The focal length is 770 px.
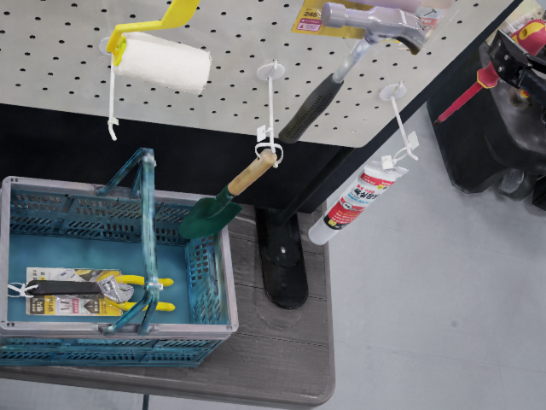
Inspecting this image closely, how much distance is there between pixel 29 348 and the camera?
96.7 cm

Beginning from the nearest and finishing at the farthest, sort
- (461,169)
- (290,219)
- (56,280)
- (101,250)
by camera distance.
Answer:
(56,280), (101,250), (290,219), (461,169)

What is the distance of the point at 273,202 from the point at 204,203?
12.75 inches

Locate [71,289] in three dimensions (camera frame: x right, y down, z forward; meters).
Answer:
(-0.277, 0.117, 1.064)

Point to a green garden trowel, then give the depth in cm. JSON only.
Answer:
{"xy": [207, 220], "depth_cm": 101.6}

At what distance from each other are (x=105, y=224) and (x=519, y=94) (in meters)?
1.745

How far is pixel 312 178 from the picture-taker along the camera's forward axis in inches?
48.34

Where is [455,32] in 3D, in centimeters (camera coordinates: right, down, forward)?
(20.7, -19.6, 87.7)

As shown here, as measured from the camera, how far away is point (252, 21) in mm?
809

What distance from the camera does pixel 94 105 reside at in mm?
906

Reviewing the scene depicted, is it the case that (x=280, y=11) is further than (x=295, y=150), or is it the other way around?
(x=295, y=150)

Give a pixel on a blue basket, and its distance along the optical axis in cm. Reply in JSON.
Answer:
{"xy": [164, 254], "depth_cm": 118.1}

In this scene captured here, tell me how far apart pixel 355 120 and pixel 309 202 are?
303 millimetres

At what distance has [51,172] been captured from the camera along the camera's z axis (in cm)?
111.9

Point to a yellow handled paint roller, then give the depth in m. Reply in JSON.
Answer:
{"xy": [153, 62], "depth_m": 0.686}

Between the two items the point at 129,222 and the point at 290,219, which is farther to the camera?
the point at 290,219

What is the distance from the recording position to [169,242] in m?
1.183

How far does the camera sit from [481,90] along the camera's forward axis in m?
2.504

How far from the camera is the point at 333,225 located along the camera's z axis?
106.7 centimetres

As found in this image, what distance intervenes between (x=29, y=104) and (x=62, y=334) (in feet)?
0.898
